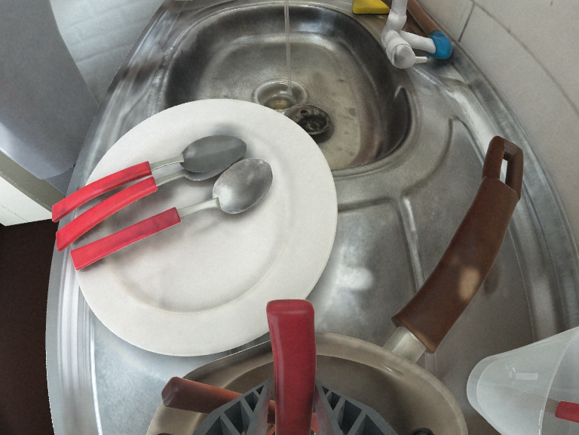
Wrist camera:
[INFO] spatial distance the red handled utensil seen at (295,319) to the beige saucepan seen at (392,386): 5.4 inches.
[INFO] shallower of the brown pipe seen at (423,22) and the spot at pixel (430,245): The spot at pixel (430,245).
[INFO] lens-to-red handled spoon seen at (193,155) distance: 9.1 inches.
